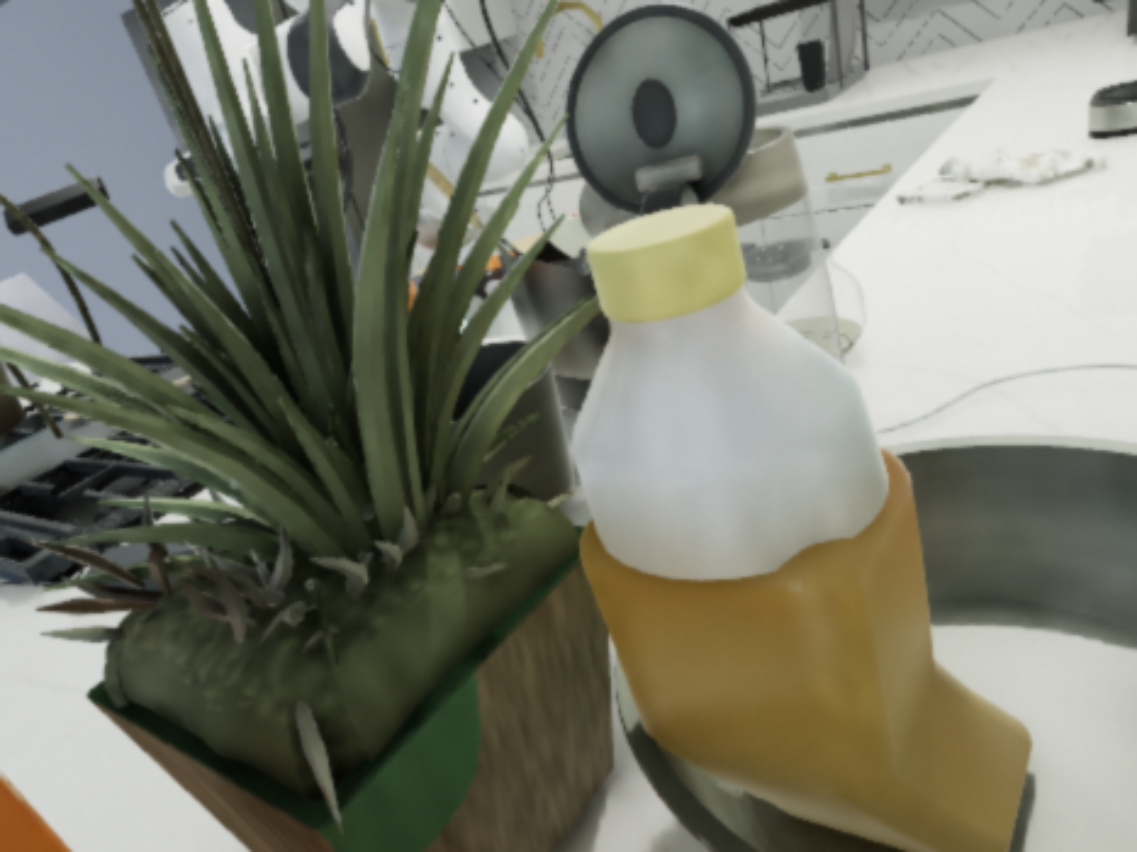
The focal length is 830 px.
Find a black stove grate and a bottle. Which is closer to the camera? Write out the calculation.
Black stove grate: at (86, 463), depth ≈ 102.1 cm
Bottle: at (775, 607), depth ≈ 22.1 cm
Comparison: 22.1 < 102.1
Closer to the camera: bottle
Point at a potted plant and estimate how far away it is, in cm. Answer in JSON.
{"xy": [466, 636], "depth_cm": 30.7}
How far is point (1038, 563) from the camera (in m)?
0.386
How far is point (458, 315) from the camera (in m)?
0.304
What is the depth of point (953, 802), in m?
0.266
